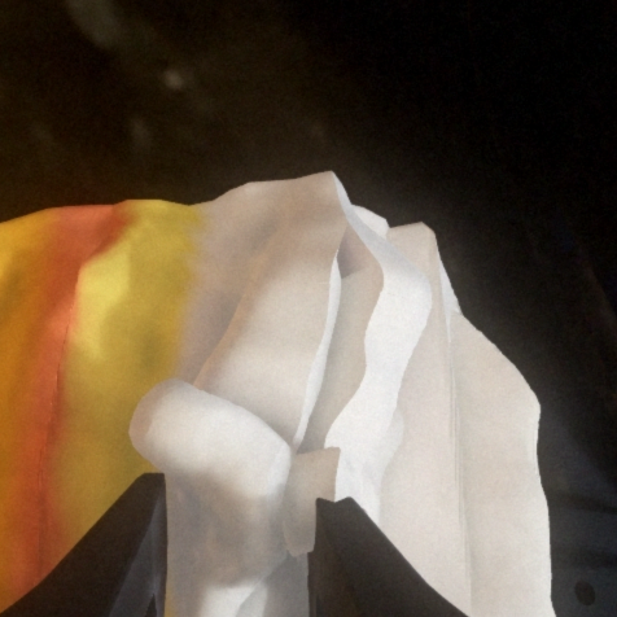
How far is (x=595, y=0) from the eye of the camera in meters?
0.178

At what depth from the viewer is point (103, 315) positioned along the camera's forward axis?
0.137 m

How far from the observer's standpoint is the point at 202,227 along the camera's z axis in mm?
154

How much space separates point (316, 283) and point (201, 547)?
4.0cm

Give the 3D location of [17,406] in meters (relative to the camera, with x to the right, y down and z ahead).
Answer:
(-0.041, 0.014, 0.122)

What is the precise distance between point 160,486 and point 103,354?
0.039 meters

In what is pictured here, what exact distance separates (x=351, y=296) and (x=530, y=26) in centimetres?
10.4

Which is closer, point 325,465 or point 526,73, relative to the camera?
point 325,465

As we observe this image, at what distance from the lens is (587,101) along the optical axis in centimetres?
18.2

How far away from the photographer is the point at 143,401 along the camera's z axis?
10.2 centimetres

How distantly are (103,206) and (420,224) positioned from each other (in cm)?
6.0

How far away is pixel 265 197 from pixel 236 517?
6.9 centimetres

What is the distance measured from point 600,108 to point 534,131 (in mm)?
22

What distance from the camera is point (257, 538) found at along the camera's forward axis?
0.096 meters

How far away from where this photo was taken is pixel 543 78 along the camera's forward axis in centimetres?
19.4

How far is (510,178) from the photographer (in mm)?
212

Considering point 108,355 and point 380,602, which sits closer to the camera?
point 380,602

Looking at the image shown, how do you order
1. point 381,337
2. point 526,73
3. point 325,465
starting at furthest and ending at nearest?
1. point 526,73
2. point 381,337
3. point 325,465

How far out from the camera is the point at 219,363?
116mm

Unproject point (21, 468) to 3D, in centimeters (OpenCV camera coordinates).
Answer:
(-3.9, 2.2, 11.7)

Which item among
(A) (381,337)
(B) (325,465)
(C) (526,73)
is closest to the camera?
(B) (325,465)

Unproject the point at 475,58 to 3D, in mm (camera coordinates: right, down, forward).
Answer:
(43, -65, 224)
